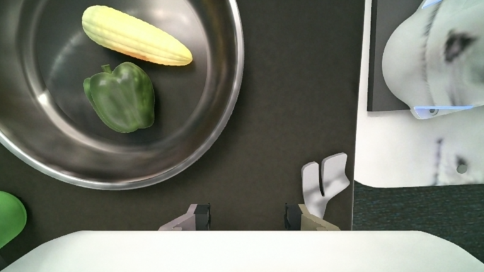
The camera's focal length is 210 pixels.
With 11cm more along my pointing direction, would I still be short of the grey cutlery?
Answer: no
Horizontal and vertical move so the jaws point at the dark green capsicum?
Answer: left by 9.8cm, up by 9.6cm
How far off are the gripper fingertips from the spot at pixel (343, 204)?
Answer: 13.4cm
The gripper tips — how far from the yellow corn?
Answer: 17.7cm
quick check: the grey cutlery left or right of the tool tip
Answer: right
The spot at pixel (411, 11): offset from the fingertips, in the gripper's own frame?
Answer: right by 25.4cm, up by 21.9cm, forward by 19.9cm
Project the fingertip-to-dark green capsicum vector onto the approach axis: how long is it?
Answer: 2.6cm
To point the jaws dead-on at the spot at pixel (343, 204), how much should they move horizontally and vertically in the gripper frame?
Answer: right by 11.0cm, down by 3.0cm
